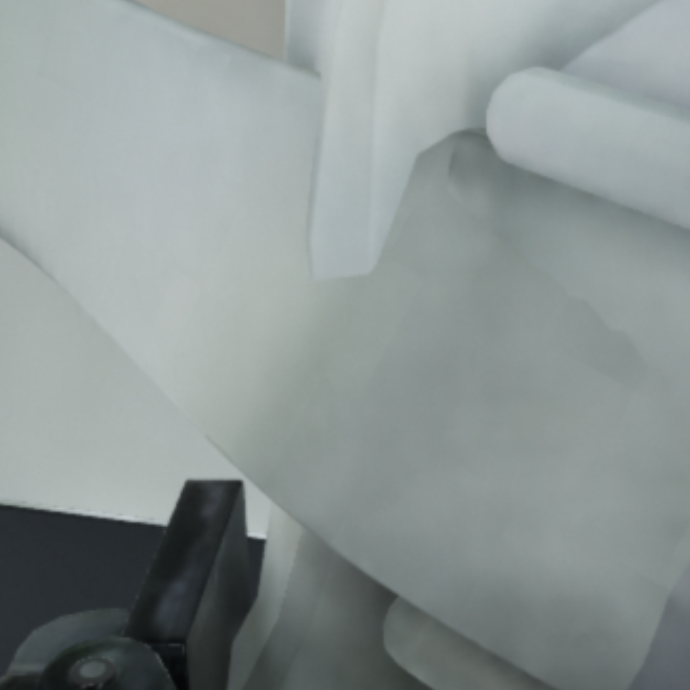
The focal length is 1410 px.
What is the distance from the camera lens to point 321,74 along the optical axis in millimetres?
147

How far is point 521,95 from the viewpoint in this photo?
12.4cm

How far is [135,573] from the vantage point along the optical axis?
537mm

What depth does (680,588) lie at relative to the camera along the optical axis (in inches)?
5.02

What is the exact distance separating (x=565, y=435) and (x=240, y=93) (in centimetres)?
5.3

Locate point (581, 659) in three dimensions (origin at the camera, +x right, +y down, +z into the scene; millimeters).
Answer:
(23, 30, 137)

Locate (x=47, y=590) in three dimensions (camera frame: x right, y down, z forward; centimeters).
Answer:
(-11.0, 9.1, 54.7)

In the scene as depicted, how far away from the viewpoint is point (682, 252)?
11.8 centimetres

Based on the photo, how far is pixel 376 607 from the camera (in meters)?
0.163

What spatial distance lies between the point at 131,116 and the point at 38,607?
41.3 centimetres

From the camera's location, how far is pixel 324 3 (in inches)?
5.89

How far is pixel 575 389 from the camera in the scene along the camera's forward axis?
0.424 feet

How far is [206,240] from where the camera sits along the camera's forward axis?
0.160m

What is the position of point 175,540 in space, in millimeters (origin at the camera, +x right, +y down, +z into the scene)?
(-20, 23, 171)
